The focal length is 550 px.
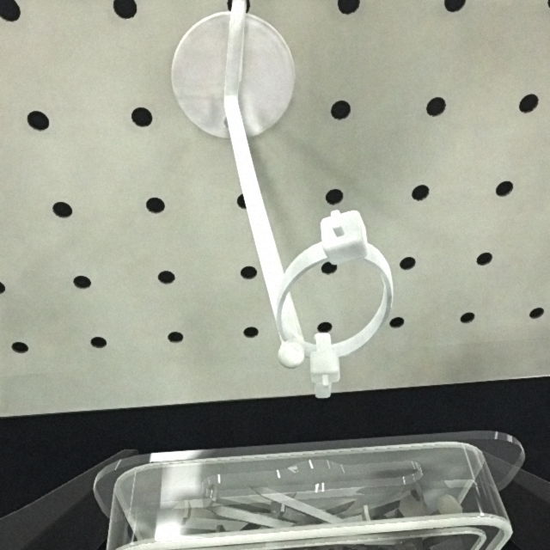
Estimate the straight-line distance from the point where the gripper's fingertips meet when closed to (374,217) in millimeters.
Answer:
101

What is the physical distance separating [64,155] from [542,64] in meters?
0.143

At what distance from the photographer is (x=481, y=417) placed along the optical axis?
35.3 cm

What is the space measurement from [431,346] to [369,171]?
8.9 centimetres

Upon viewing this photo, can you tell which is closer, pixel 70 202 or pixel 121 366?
pixel 70 202

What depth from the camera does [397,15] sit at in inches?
5.79

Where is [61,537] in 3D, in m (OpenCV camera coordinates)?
(-0.028, 0.034, 0.071)

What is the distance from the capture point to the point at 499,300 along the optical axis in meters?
0.215

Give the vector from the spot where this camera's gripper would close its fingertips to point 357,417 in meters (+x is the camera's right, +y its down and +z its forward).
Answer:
(0.048, 0.050, 0.238)

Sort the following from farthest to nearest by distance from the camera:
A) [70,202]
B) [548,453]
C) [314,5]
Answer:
[548,453] > [70,202] > [314,5]

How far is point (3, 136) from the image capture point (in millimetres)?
156

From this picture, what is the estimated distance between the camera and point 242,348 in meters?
0.217

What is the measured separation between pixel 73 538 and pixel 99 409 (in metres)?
0.164

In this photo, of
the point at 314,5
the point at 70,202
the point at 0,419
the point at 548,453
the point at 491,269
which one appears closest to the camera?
the point at 314,5

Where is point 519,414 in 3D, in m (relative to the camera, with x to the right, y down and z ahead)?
(0.158, 0.090, 0.353)

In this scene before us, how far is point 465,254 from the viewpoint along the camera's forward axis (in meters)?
0.199

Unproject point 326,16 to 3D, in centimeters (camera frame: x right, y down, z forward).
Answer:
(1.4, -6.9, 14.6)

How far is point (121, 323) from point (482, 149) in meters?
0.139

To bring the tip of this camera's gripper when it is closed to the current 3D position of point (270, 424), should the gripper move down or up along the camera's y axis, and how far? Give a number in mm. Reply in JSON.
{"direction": "down", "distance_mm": 54}

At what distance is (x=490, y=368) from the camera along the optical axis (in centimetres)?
23.9

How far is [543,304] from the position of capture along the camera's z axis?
219mm

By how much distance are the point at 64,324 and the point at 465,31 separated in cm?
16.3

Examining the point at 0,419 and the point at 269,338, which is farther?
the point at 0,419

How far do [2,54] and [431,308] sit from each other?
167mm

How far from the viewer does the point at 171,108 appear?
15.6cm

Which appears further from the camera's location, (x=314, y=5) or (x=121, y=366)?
(x=121, y=366)

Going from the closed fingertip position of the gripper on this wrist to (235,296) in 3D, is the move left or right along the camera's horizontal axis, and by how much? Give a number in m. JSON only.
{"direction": "left", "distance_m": 0.020}
